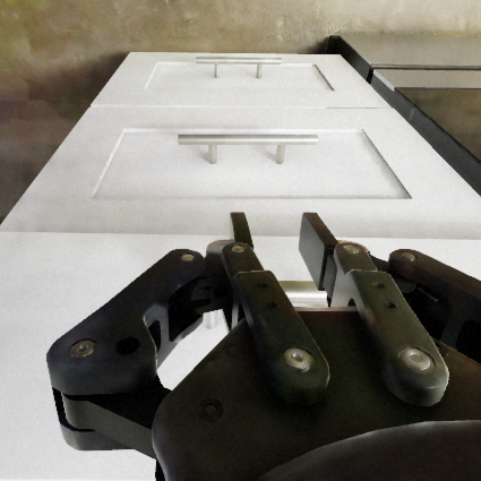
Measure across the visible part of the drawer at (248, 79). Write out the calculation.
Physical size ≈ 44.6 cm
Opposite edges: (109, 79), (365, 80)
Size in pixels = √((365 − 109)² + (80 − 79)²) = 256 px
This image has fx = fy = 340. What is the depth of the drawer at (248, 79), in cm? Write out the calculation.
Distance from the camera = focal length × physical size ÷ size in pixels = 340 × 44.6 ÷ 256 = 59.2 cm
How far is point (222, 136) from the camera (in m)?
0.362
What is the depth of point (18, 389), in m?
0.166
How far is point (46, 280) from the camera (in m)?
0.218
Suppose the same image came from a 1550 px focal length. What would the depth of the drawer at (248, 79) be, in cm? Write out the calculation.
Distance from the camera = focal length × physical size ÷ size in pixels = 1550 × 44.6 ÷ 256 = 270.0 cm
